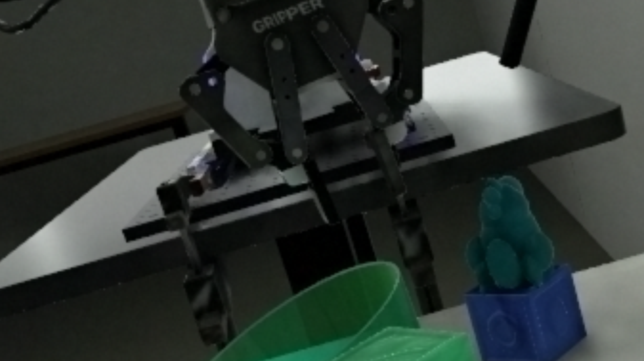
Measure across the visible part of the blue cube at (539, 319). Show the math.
Physical size ≈ 7.4 cm
Edge pixels: (476, 337), (580, 308)
Size in the image = √((580 - 476)² + (337 - 308)²) = 108 px
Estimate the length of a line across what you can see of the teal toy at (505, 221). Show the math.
Physical size ≈ 7.2 cm
Edge pixels: (499, 179), (515, 290)
Size in the image = √((515 - 499)² + (290 - 179)²) = 112 px
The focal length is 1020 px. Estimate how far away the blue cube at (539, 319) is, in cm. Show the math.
Depth = focal length × physical size / size in the image = 1020 × 7.4 / 108 = 69.9 cm
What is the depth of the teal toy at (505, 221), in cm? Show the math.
Depth = focal length × physical size / size in the image = 1020 × 7.2 / 112 = 65.6 cm
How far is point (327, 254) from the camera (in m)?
1.033
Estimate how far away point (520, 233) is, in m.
0.664
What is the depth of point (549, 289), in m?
0.674
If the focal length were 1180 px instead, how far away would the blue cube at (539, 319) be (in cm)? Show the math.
Depth = focal length × physical size / size in the image = 1180 × 7.4 / 108 = 80.9 cm
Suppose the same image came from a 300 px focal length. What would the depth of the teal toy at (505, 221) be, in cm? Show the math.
Depth = focal length × physical size / size in the image = 300 × 7.2 / 112 = 19.3 cm
